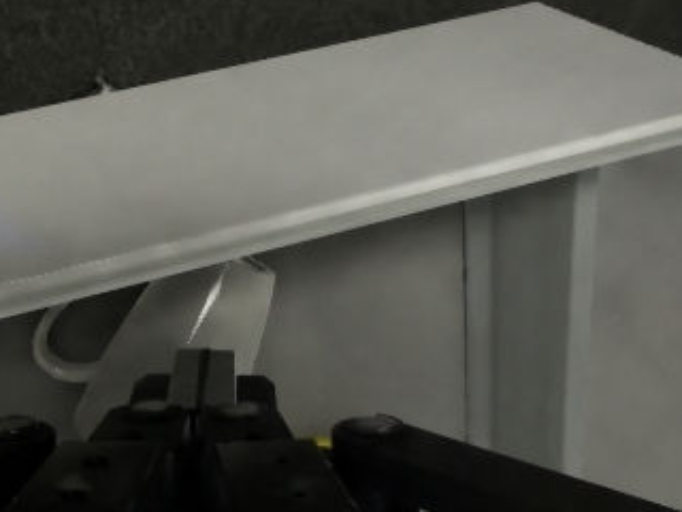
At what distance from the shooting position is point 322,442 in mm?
530

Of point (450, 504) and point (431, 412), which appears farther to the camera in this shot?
point (431, 412)

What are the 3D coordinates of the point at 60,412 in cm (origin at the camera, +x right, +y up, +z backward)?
(-14.3, -8.0, -47.6)

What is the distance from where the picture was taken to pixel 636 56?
420 millimetres

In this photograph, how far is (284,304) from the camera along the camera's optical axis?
498 millimetres

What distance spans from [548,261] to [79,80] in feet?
2.532

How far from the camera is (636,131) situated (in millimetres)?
359

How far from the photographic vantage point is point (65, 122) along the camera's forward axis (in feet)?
1.335

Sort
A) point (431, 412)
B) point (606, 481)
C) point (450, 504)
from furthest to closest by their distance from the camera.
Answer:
point (606, 481)
point (431, 412)
point (450, 504)

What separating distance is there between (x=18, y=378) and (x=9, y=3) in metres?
0.702

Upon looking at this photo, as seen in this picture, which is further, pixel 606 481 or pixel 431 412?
pixel 606 481

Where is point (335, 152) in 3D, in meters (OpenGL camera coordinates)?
(-0.002, 0.039, -0.357)

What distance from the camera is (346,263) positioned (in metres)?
0.501

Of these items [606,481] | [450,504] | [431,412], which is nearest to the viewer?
[450,504]

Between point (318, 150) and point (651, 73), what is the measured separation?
14.5 centimetres

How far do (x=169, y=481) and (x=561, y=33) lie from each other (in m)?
0.389

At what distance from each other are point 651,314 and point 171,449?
2.898ft

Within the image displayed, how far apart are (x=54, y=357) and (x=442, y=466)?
0.361 meters

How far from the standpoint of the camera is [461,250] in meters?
0.526

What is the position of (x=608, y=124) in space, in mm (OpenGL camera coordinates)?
(98, 49, -360)

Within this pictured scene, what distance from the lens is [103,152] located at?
1.228 feet

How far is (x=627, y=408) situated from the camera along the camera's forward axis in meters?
0.829
